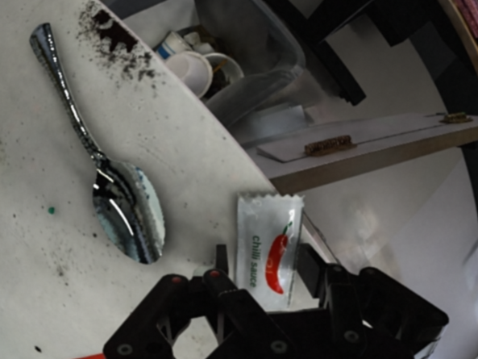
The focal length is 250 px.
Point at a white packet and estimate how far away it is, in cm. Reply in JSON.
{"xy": [273, 251], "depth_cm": 15.8}
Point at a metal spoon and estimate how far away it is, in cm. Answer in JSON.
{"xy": [136, 209], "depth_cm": 15.2}
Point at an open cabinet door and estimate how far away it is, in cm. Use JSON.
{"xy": [380, 142], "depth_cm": 21.9}
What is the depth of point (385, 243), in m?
1.115
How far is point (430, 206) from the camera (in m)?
1.065
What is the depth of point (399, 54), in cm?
85.3
